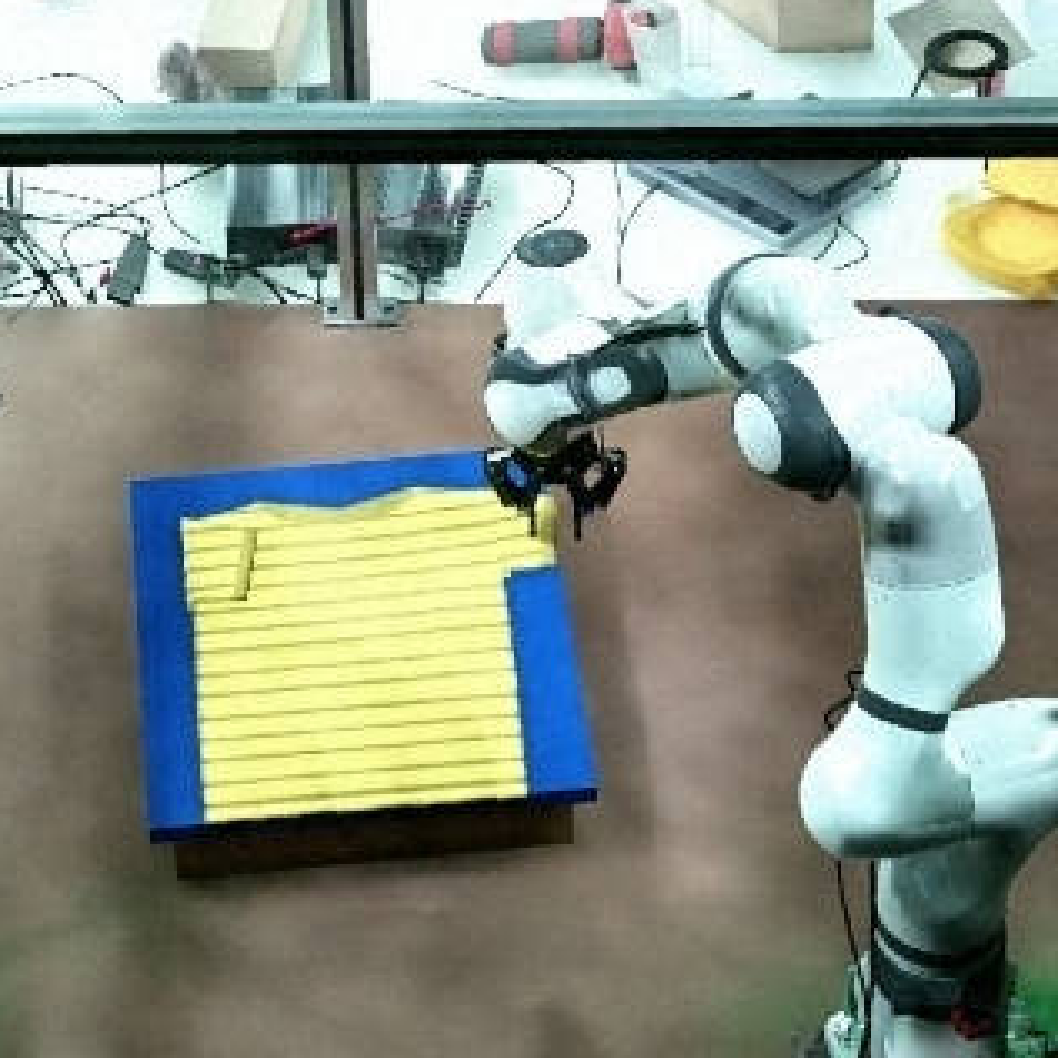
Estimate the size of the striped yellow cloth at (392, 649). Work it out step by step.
Physical size ≈ 29.9 cm
Edge pixels: (194, 665), (510, 640)
Size in pixels = √((510 − 194)² + (665 − 640)²) = 317 px
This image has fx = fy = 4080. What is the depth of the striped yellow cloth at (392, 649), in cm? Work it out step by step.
Depth = focal length × physical size / size in pixels = 4080 × 29.9 / 317 = 384.8 cm
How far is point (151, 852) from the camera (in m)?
3.799
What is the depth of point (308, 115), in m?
2.693
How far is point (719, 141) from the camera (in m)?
2.694
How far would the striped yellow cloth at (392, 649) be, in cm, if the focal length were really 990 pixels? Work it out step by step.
Depth = focal length × physical size / size in pixels = 990 × 29.9 / 317 = 93.4 cm
